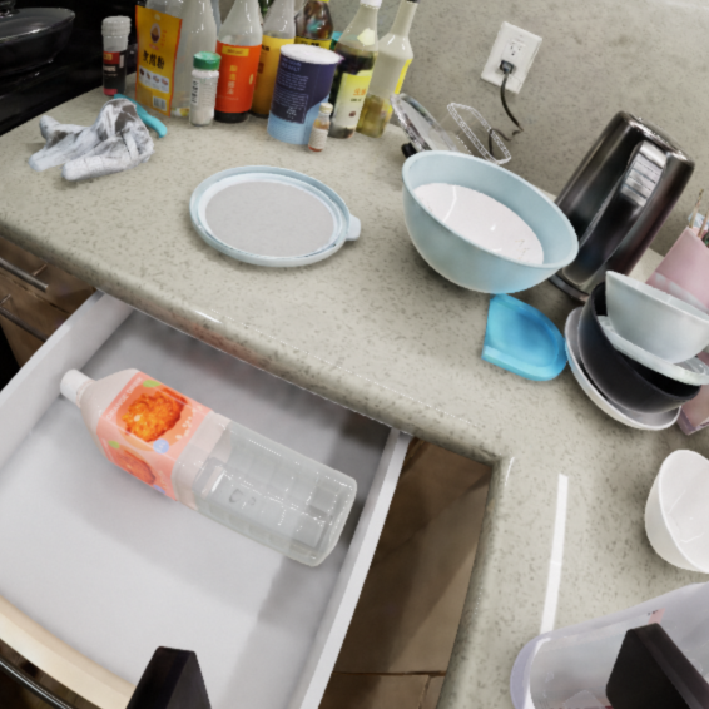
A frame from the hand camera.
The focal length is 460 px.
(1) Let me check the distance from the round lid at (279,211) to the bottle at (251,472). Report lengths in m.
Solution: approx 0.307m
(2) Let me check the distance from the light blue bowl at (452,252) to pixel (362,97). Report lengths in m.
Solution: approx 0.375m
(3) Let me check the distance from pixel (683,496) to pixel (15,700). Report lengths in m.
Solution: approx 1.325m
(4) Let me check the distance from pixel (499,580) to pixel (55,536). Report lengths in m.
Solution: approx 0.392m
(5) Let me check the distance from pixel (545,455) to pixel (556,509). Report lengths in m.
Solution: approx 0.055m
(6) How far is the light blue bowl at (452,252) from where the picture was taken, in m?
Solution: Its depth is about 0.433m.
